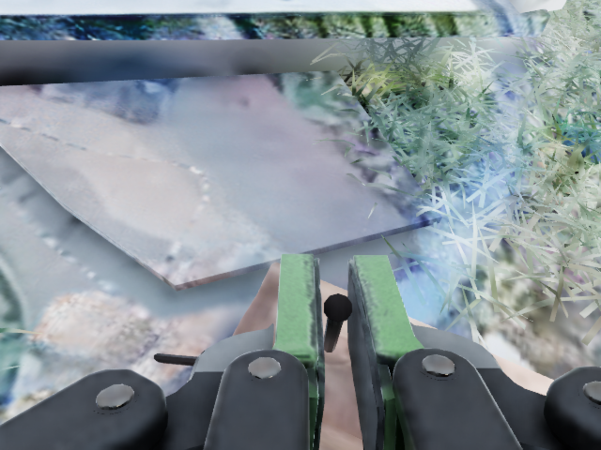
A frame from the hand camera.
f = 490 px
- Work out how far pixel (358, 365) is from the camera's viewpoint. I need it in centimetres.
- From where the picture was taken, pixel (358, 365) is about 9.1 cm away.
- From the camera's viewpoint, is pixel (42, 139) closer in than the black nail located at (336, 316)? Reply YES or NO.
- NO
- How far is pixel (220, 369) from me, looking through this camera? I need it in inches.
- The depth of pixel (220, 369) is 3.0 in.
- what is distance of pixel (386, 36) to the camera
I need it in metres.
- Pixel (386, 36) sits 0.236 m from the camera.
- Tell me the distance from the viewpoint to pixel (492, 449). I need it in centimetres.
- Seen from the camera, pixel (492, 449) lies at a depth of 5.4 cm.
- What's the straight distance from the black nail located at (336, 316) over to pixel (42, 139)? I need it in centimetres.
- From the black nail located at (336, 316) to pixel (42, 139) it is 19.6 cm.
